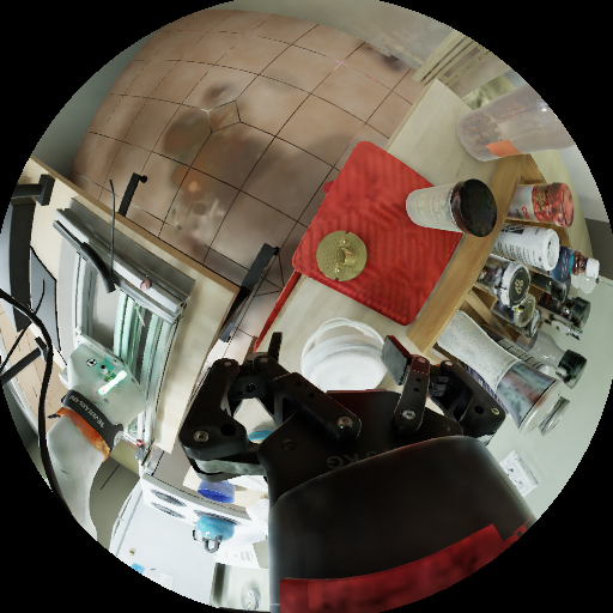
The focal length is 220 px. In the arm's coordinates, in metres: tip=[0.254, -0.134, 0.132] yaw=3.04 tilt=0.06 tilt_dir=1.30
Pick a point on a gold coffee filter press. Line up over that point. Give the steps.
Gold coffee filter press: at (351, 258)
Where the gripper would land: (321, 300)
Gap right in the picture ~ 0.021 m
Gap up in the picture ~ 0.058 m
Picture right, in the arm's axes = (cos(yaw), sin(yaw)) = (cos(3.04), sin(3.04)) = (-0.995, 0.101)
Picture up, in the arm's axes = (-sin(yaw), cos(yaw)) = (-0.101, -0.995)
Move = gap right * picture right + gap up * picture up = 0.021 * (-0.995, 0.101) + 0.058 * (-0.101, -0.995) = (-0.027, -0.056) m
Goal = tip + move = (0.254, -0.134) + (-0.027, -0.056) = (0.227, -0.190) m
Distance to move = sqrt((-0.027)**2 + (-0.056)**2) = 0.062 m
Lined up already (within 0.02 m)? 0.062 >= 0.02, so no
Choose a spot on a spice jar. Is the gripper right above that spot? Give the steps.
Spice jar: at (523, 201)
Where the gripper would land: (321, 300)
Gap right in the picture ~ 0.252 m
Gap up in the picture ~ 0.177 m
Picture right, in the arm's axes = (cos(yaw), sin(yaw)) = (cos(3.04), sin(3.04)) = (-0.995, 0.101)
Picture up, in the arm's axes = (-sin(yaw), cos(yaw)) = (-0.101, -0.995)
Move = gap right * picture right + gap up * picture up = 0.252 * (-0.995, 0.101) + 0.177 * (-0.101, -0.995) = (-0.269, -0.151) m
Goal = tip + move = (0.254, -0.134) + (-0.269, -0.151) = (-0.015, -0.285) m
Distance to move = sqrt((-0.269)**2 + (-0.151)**2) = 0.308 m
Lined up (within 0.02 m)? 0.308 >= 0.02, so no
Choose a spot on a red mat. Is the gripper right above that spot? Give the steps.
Red mat: at (392, 248)
Where the gripper would land: (321, 300)
Gap right in the picture ~ 0.079 m
Gap up in the picture ~ 0.072 m
Picture right, in the arm's axes = (cos(yaw), sin(yaw)) = (cos(3.04), sin(3.04)) = (-0.995, 0.101)
Picture up, in the arm's axes = (-sin(yaw), cos(yaw)) = (-0.101, -0.995)
Move = gap right * picture right + gap up * picture up = 0.079 * (-0.995, 0.101) + 0.072 * (-0.101, -0.995) = (-0.086, -0.064) m
Goal = tip + move = (0.254, -0.134) + (-0.086, -0.064) = (0.168, -0.198) m
Distance to move = sqrt((-0.086)**2 + (-0.064)**2) = 0.107 m
Lined up (within 0.02 m)? 0.107 >= 0.02, so no
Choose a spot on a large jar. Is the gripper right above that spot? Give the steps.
Large jar: at (483, 143)
Where the gripper would land: (321, 300)
Gap right in the picture ~ 0.188 m
Gap up in the picture ~ 0.239 m
Picture right, in the arm's axes = (cos(yaw), sin(yaw)) = (cos(3.04), sin(3.04)) = (-0.995, 0.101)
Picture up, in the arm's axes = (-sin(yaw), cos(yaw)) = (-0.101, -0.995)
Move = gap right * picture right + gap up * picture up = 0.188 * (-0.995, 0.101) + 0.239 * (-0.101, -0.995) = (-0.211, -0.219) m
Goal = tip + move = (0.254, -0.134) + (-0.211, -0.219) = (0.043, -0.353) m
Distance to move = sqrt((-0.211)**2 + (-0.219)**2) = 0.304 m
Lined up (within 0.02 m)? 0.304 >= 0.02, so no
